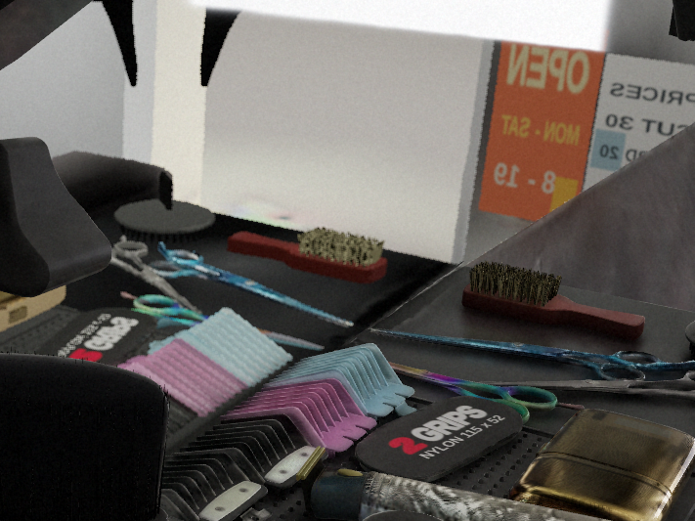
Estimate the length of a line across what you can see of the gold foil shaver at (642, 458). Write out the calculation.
True size ≈ 6.7 cm
Opposite edges: (563, 426), (689, 477)
Size in the image = sqrt((689 - 563)^2 + (477 - 426)^2) = 136 px
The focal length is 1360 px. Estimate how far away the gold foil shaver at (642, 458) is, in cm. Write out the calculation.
Distance from the camera = focal length * true size / size in the image = 1360 * 6.7 / 136 = 67.0 cm
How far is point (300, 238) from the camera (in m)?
0.774
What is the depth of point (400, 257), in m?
0.913
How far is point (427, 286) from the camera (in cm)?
96.9
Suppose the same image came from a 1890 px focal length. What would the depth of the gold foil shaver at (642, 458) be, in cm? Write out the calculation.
Distance from the camera = focal length * true size / size in the image = 1890 * 6.7 / 136 = 93.1 cm
